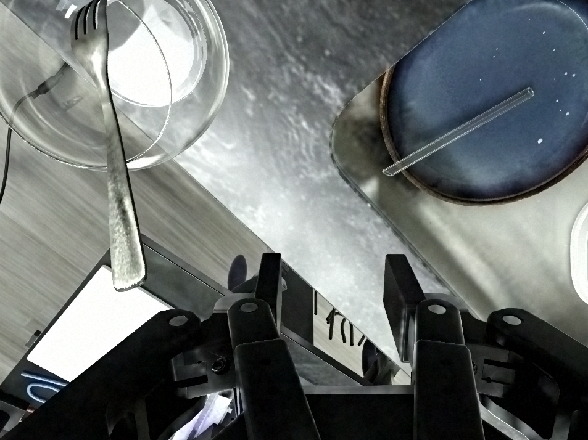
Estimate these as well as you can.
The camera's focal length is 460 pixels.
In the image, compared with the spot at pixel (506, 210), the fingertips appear lower.
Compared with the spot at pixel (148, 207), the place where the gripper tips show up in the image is lower.
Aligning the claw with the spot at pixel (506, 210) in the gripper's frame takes 217 millimetres to the right and 83 millimetres down.
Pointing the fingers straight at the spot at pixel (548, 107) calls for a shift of 225 millimetres to the right and 35 millimetres up.
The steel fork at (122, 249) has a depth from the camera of 209 millimetres.
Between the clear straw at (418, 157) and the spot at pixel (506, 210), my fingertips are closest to the clear straw at (418, 157).
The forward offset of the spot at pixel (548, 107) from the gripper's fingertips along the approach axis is 290 millimetres.
